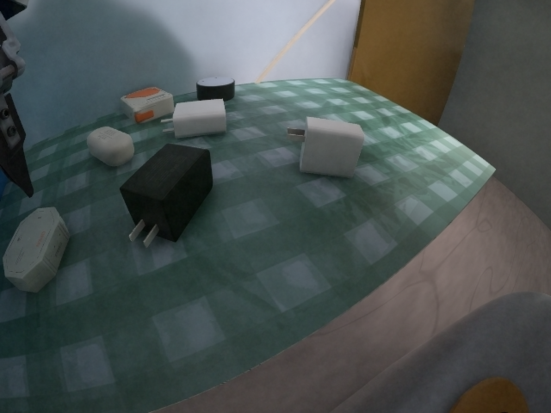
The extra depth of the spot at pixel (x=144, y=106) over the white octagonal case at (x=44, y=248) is 158mm.
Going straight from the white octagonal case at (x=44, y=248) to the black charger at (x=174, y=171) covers 113mm.
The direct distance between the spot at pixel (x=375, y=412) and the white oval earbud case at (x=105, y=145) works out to 333mm.
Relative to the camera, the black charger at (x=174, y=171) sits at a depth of 147mm.
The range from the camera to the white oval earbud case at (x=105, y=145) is 196mm.
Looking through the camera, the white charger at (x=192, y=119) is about 243mm away.
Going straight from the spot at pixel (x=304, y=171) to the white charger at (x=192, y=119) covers 135mm.
